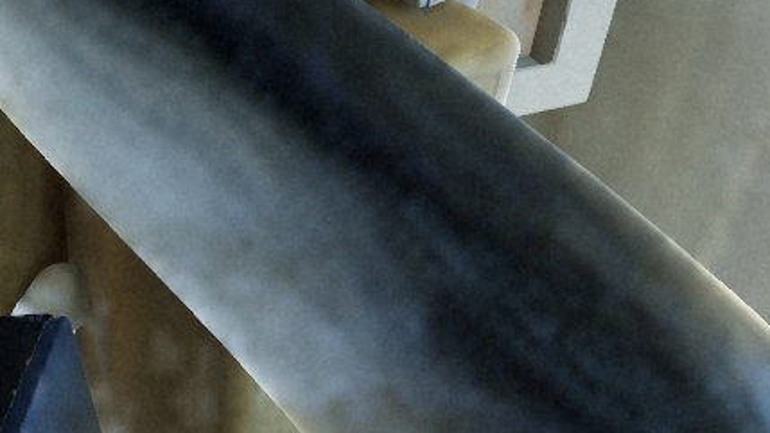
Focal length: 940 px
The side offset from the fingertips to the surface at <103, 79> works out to 1.4 inches left.
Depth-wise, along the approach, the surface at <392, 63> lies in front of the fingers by 0.4 inches.
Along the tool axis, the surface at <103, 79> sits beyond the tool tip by 1.2 inches.
